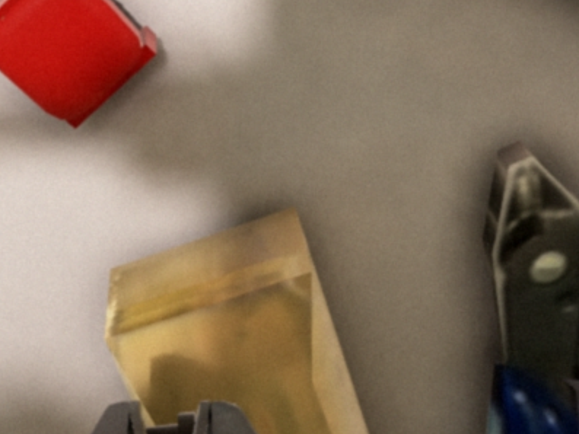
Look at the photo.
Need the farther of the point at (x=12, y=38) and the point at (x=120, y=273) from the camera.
point at (x=120, y=273)

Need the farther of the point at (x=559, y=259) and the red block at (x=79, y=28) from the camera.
point at (x=559, y=259)

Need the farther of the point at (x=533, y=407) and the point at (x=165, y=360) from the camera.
point at (x=533, y=407)

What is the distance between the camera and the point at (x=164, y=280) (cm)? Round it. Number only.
13

